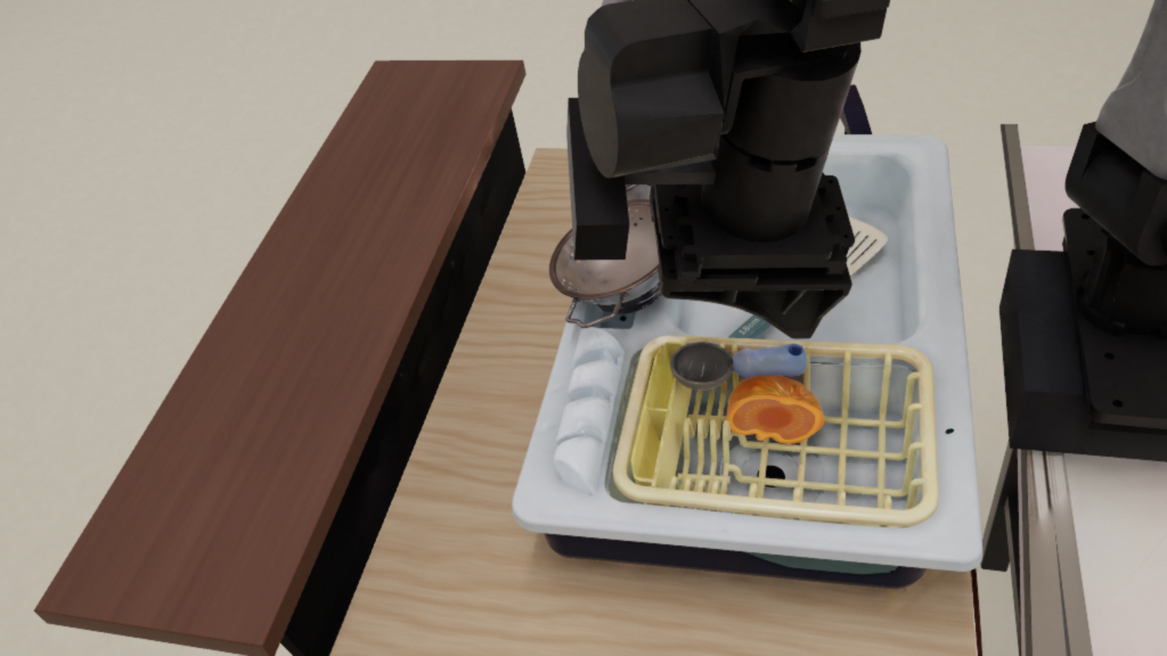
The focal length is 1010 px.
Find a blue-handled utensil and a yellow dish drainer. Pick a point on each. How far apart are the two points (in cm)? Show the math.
Blue-handled utensil: pixel (716, 362), depth ≈ 66.2 cm
Yellow dish drainer: pixel (657, 445), depth ≈ 65.9 cm
Difference across the image ≈ 6.7 cm
Depth difference = 66.2 − 65.9 = 0.3 cm
Distance = √(difference across the image² + depth difference²) = √(6.7² + 0.3²) = 6.7 cm
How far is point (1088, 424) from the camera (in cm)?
65.1
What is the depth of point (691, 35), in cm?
41.4
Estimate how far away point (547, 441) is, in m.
0.64
